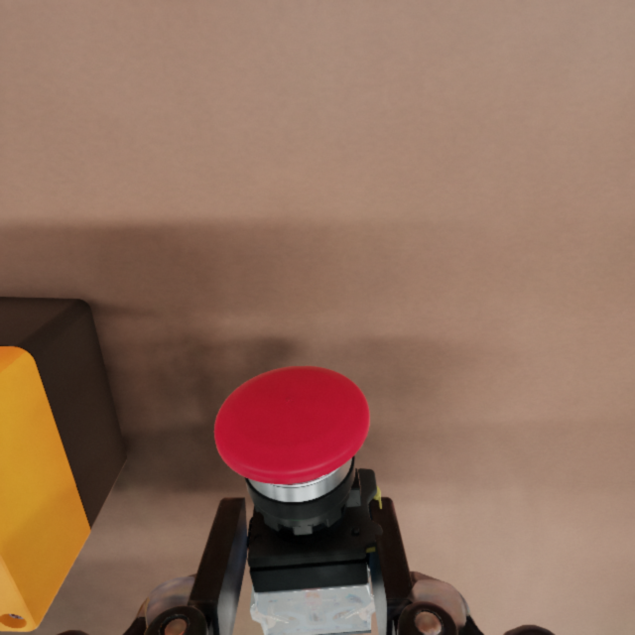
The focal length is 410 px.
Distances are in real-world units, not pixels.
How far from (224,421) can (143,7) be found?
10.6cm

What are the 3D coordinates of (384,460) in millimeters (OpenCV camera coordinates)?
(28, 61, 176)

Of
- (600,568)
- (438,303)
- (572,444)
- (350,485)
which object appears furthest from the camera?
(600,568)

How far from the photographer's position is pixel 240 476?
0.592ft

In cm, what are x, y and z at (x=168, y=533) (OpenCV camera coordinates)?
(-7.1, 10.3, 19.8)

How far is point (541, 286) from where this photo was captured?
140 millimetres

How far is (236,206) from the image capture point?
5.05 inches

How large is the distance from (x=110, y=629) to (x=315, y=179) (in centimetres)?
27.2

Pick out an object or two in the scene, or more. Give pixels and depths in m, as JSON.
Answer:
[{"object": "red button", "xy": [256, 437], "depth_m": 0.093}]

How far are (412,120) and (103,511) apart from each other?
20.5 cm

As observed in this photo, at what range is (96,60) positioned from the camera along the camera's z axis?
0.11m

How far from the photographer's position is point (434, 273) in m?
0.14

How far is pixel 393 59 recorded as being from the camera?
0.11m

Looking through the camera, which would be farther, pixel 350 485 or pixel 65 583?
pixel 65 583

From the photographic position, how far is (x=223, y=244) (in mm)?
134

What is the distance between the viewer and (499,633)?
0.24 meters

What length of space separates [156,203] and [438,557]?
0.20 m

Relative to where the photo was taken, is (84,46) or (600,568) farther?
(600,568)
